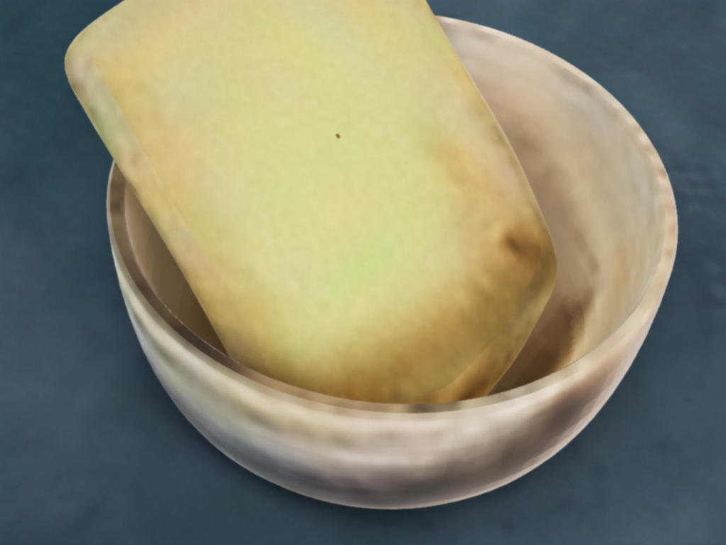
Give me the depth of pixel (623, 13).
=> 40.8 centimetres
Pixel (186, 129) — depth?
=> 26.5 centimetres
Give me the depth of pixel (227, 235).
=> 26.3 centimetres
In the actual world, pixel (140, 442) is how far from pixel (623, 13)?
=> 20.2 centimetres
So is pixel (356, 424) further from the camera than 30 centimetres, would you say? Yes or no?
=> no
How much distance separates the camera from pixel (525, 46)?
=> 31.3 centimetres
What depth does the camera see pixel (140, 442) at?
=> 29.8 centimetres
